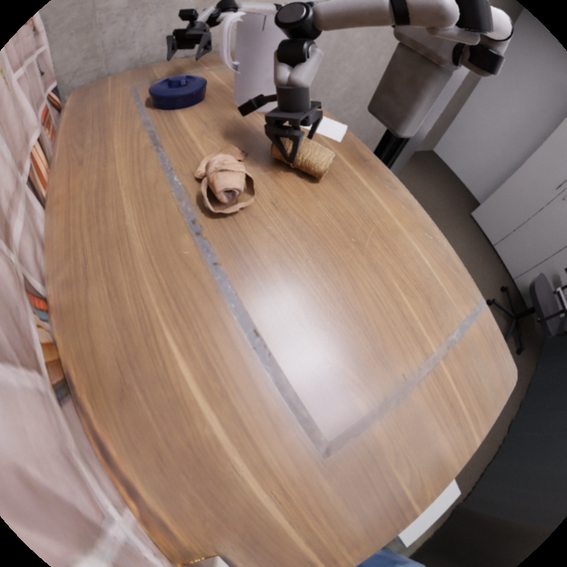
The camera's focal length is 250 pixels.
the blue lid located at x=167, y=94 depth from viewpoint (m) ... 0.446
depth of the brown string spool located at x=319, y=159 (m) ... 0.411
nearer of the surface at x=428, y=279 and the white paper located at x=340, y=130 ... surface at x=428, y=279
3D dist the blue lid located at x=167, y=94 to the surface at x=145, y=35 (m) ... 0.505
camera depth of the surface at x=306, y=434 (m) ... 0.279
